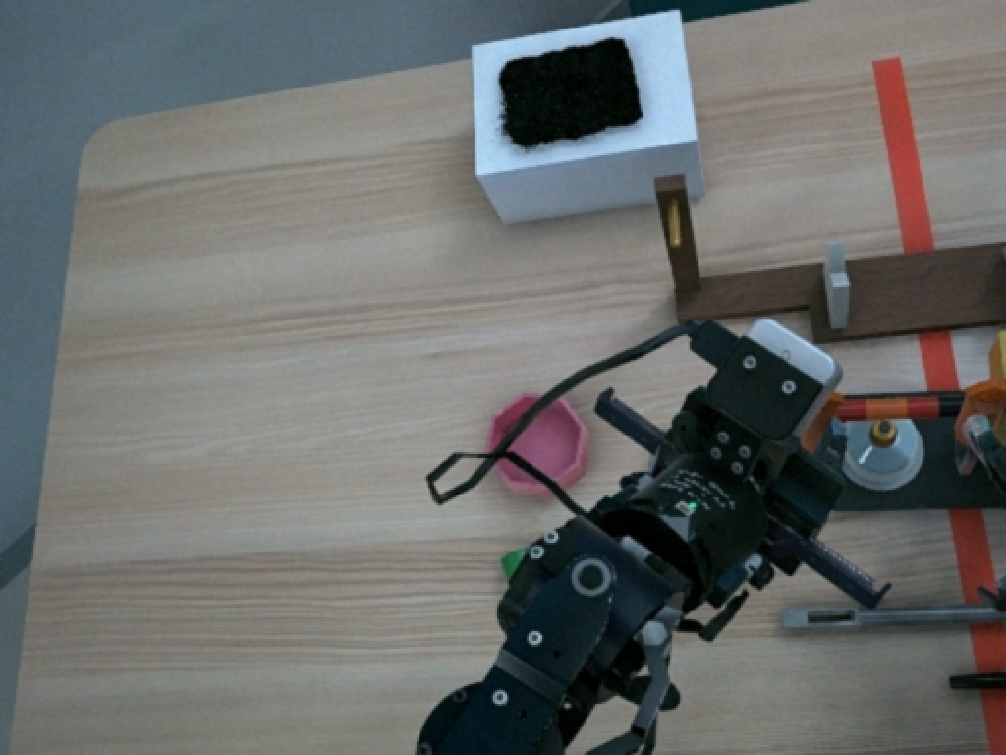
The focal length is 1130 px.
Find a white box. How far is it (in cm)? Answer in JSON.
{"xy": [557, 187], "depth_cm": 81.0}
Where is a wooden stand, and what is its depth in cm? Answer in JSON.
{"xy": [865, 309], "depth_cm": 76.1}
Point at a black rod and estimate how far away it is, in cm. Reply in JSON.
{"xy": [985, 679], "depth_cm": 66.5}
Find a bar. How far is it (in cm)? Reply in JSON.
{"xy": [971, 610], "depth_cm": 67.8}
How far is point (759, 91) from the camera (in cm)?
85.1
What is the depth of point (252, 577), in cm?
80.5
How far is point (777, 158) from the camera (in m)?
0.83
